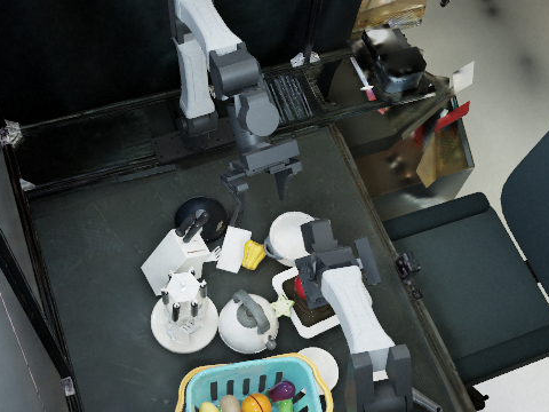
Prompt: Distance of the toy bell pepper near (255, 250) from the lens in meters? Format: JSON
Response: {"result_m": 1.59}

Prompt: From where this photo was taken, how far away is the toy eggplant near (280, 393) in meters? Format: JSON
Response: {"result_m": 1.43}

Prompt: Do you think the toy basket near (294, 371) or the spot at pixel (256, 38) is closer to the camera? Format: JSON
Response: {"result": "toy basket near (294, 371)"}

Prompt: Range to the toy kettle near (261, 337) in meters? Format: JSON
Response: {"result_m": 1.49}

Prompt: distance camera the spot at pixel (142, 409)
(in meters) Format: JSON
Response: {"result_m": 1.45}

Prompt: how far the toy bell pepper near (255, 250) from the spot at pixel (17, 232)
(in meters) Format: JSON
Response: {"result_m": 0.48}

